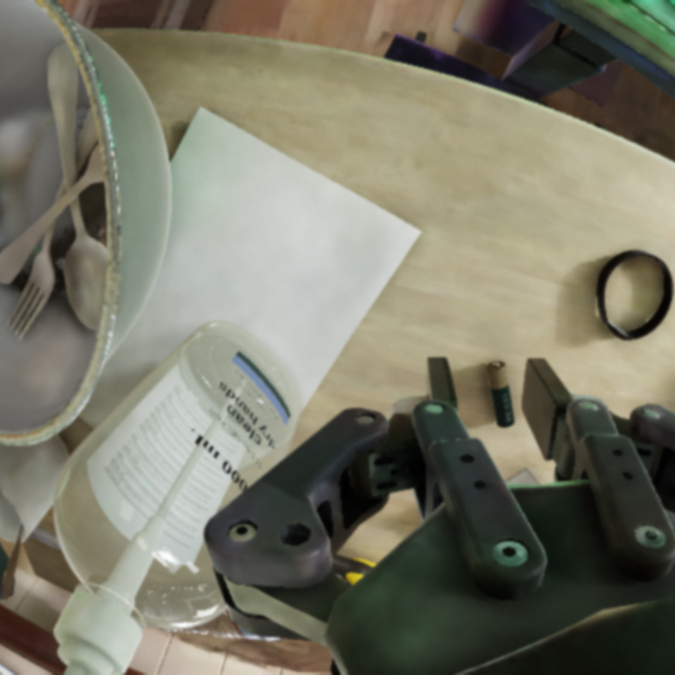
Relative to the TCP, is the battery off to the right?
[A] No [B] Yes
B
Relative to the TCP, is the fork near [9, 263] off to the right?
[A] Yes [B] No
B
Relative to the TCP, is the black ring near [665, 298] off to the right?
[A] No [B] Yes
B
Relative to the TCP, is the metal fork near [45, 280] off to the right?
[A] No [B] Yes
A
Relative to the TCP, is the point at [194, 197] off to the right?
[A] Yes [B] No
B
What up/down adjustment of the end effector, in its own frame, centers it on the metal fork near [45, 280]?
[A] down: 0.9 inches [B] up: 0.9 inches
B
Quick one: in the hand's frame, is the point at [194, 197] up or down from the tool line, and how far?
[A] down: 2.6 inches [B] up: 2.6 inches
B
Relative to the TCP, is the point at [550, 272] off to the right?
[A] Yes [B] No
A
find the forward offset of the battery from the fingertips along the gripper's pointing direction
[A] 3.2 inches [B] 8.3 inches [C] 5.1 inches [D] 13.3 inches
C
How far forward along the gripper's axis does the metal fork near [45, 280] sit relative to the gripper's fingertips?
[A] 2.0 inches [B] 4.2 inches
B
